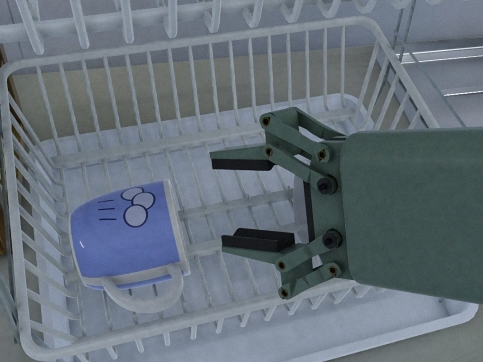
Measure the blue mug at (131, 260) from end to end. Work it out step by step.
True size ≈ 10.4 cm
Edges: (115, 190), (143, 312)
Size in the image = √((143 − 115)² + (312 − 190)²) = 125 px
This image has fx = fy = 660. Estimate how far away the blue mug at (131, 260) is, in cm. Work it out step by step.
Depth = focal length × true size ÷ size in the image = 660 × 10.4 ÷ 125 = 54.9 cm
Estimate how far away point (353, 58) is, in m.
0.92
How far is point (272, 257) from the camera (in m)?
0.45
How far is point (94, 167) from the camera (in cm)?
74.1
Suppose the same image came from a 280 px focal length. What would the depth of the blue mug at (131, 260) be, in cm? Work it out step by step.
Depth = focal length × true size ÷ size in the image = 280 × 10.4 ÷ 125 = 23.3 cm
